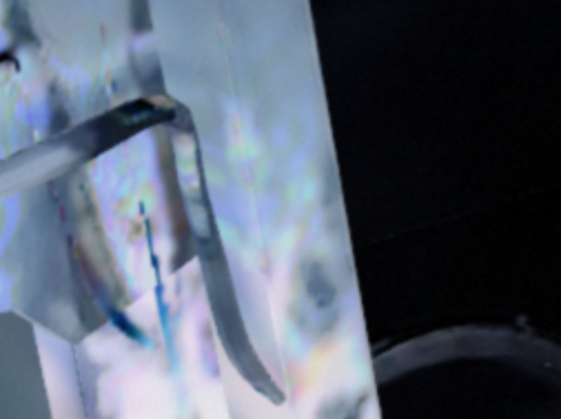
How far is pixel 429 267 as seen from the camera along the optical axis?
211.2 cm

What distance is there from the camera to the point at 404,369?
6.913 ft

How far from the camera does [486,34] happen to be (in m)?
2.03

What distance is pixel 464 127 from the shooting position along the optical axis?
2.06m

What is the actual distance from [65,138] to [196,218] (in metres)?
0.06

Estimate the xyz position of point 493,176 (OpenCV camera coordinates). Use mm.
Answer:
(158, -25, 2075)

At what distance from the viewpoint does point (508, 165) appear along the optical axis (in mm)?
2078

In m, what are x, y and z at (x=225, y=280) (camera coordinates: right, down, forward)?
(-0.016, 0.020, 0.793)

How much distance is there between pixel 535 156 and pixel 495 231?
0.241 feet

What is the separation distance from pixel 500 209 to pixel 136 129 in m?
1.38

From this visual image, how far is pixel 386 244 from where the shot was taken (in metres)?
2.09

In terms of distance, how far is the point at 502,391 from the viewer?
84.67 inches

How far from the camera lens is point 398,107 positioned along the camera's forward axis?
2027mm

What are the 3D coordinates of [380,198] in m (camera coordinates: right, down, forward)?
(0.073, -0.008, 2.046)

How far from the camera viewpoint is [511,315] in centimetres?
215.9
